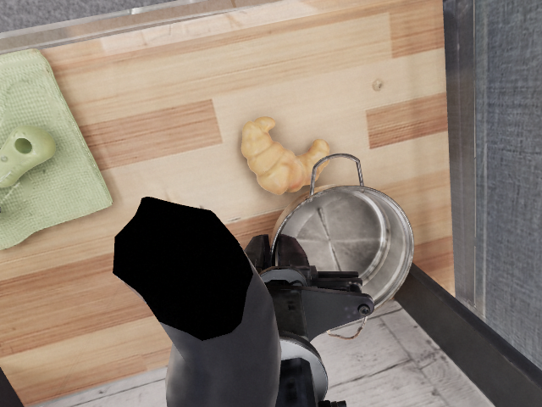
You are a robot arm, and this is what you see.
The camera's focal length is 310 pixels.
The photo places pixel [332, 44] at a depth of 21.4 cm.
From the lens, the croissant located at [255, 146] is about 20.5 cm away.
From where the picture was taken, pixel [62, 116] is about 19.4 cm away.
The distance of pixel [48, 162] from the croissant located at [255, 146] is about 13.2 cm.
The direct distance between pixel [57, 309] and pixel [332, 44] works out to 27.4 cm.
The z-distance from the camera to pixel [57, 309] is 23.3 cm.
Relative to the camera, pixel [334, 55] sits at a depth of 21.6 cm.
